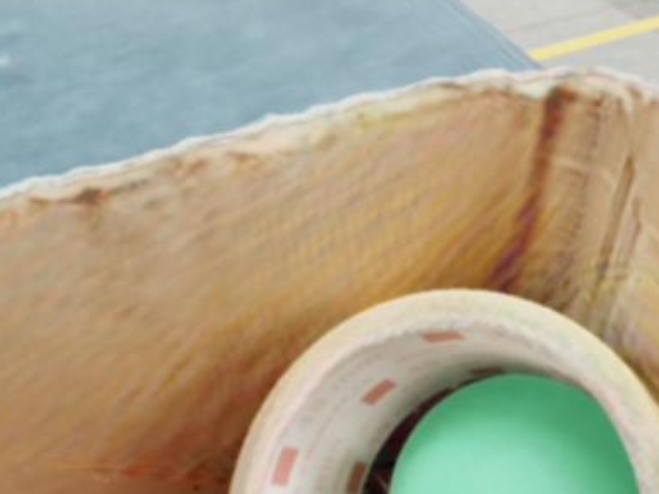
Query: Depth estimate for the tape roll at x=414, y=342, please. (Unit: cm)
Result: 18.5cm
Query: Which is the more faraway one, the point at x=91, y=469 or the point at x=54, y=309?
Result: The point at x=91, y=469
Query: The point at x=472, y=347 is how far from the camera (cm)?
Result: 19.0cm
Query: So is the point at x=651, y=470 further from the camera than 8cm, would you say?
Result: Yes
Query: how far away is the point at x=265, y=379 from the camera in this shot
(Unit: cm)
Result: 21.6cm
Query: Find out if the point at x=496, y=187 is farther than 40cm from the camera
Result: No
